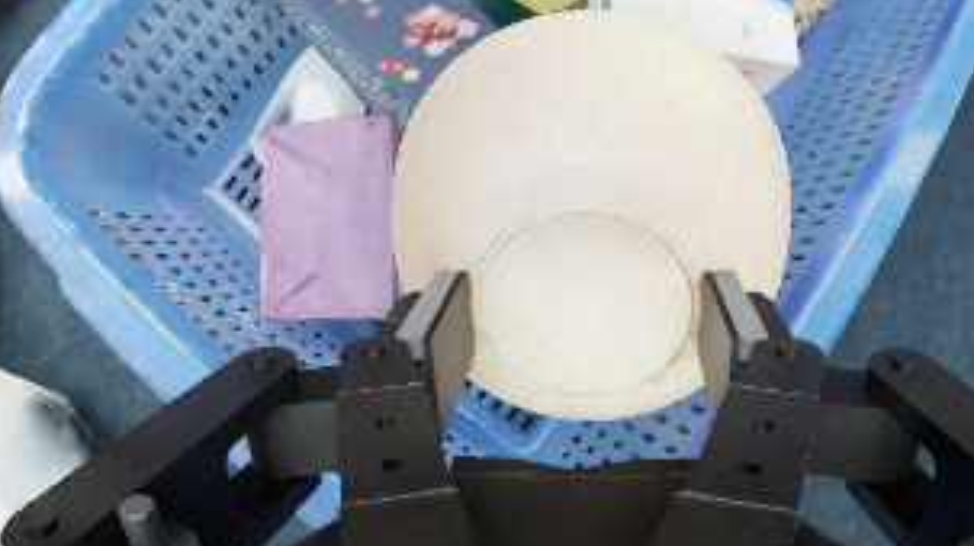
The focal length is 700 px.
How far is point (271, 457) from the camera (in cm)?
10.1
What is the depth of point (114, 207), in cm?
20.6
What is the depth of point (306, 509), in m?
0.169
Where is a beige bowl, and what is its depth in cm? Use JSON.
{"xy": [573, 300], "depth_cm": 15.3}
